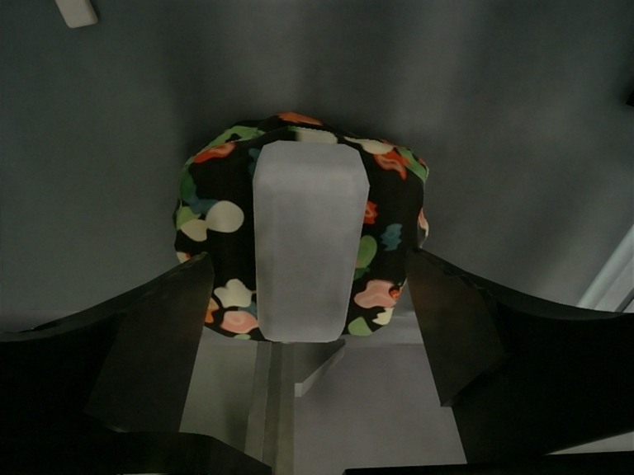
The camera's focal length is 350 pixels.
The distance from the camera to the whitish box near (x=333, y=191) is 0.116 meters.
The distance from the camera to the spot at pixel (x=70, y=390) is 0.070 meters.
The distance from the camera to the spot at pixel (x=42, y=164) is 0.192 meters.
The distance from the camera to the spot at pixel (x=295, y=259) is 0.131 meters.
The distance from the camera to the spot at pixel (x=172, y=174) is 0.199 meters.
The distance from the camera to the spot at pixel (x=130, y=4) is 0.152 meters.
